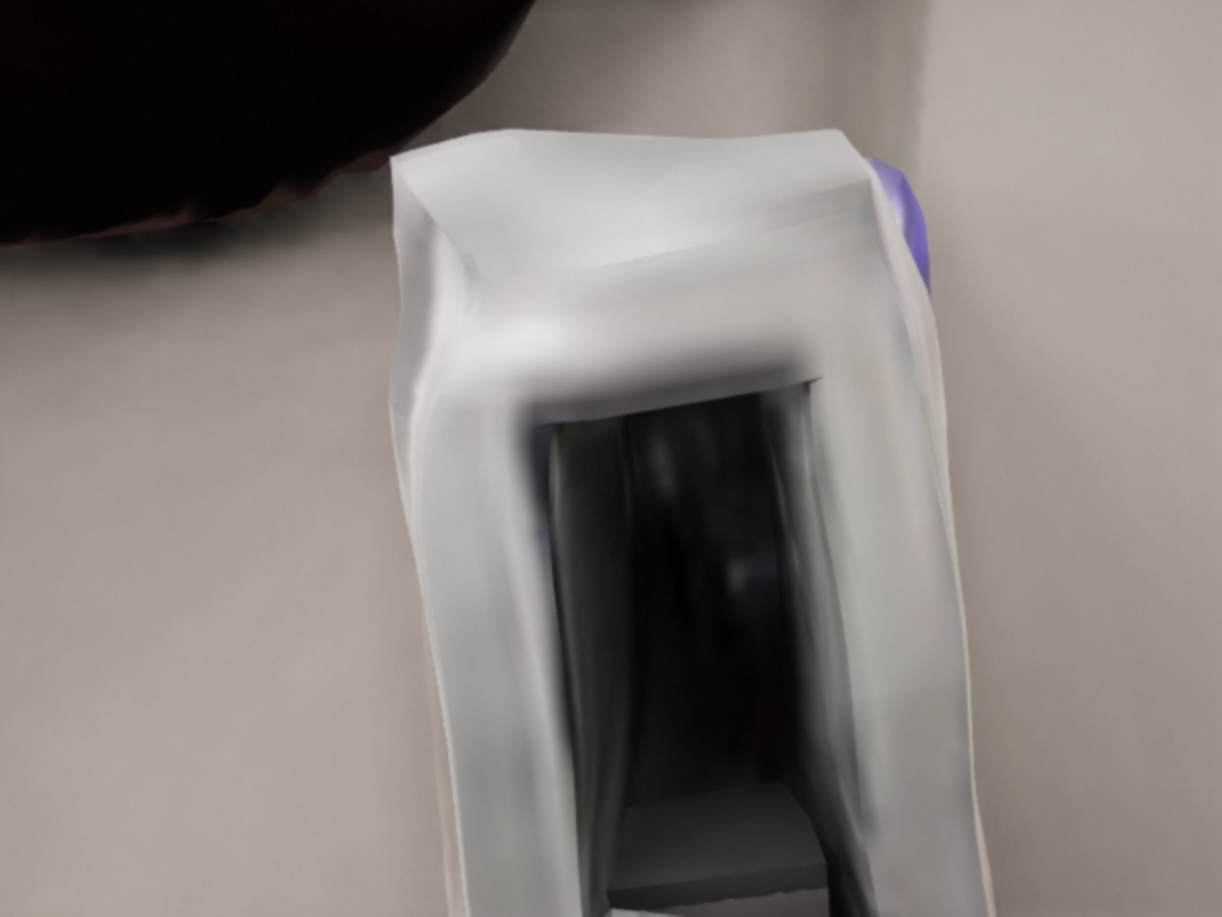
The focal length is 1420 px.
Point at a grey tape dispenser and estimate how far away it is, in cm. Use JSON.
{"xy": [743, 570], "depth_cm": 20.8}
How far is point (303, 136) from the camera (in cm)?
21.5
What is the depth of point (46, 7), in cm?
18.2
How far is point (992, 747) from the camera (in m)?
0.250
